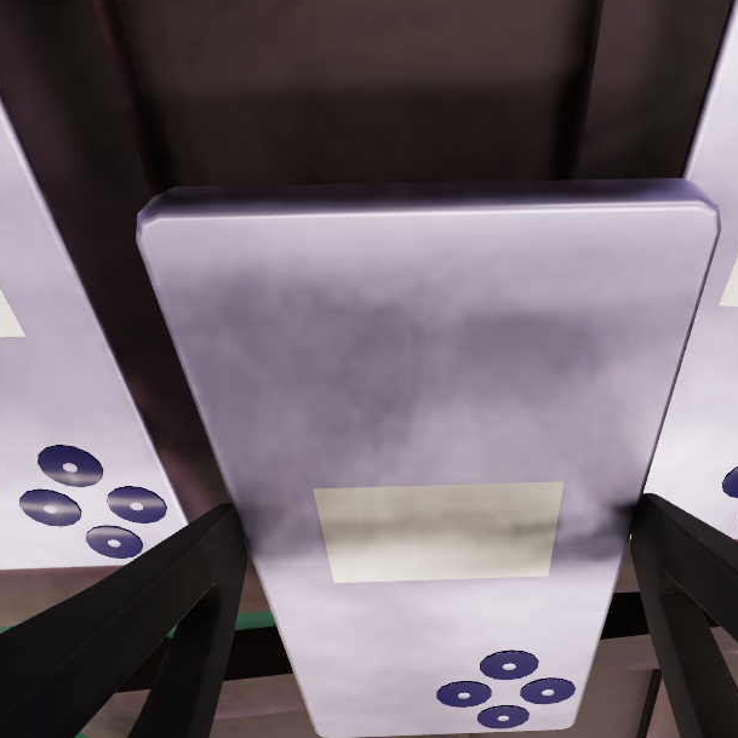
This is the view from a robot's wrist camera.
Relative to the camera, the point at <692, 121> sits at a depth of 0.096 meters.
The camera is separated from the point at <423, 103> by 0.107 meters.
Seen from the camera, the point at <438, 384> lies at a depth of 0.090 meters.
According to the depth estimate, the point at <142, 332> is 0.132 meters from the camera.
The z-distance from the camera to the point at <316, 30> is 0.102 meters.
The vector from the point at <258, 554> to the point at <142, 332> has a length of 0.052 meters.
